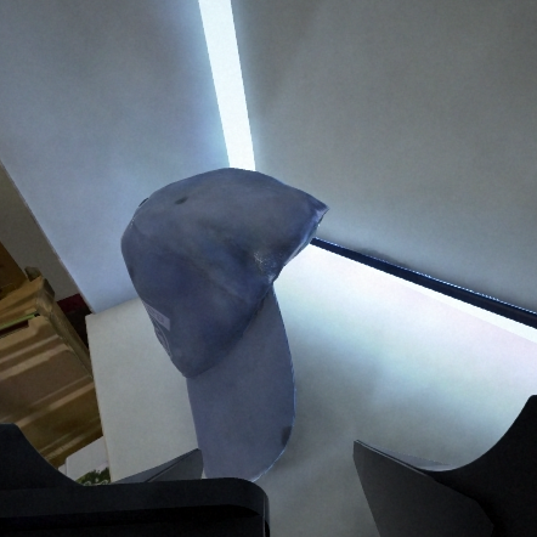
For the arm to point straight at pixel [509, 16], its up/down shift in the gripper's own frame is 236 millimetres up.
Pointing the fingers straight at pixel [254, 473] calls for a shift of 14 millimetres to the left and 63 millimetres down.
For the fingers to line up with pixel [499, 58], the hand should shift 176 millimetres to the right.
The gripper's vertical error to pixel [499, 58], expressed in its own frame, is 212 millimetres up.
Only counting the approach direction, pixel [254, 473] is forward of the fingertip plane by 35 millimetres.
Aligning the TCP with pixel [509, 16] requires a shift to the right.
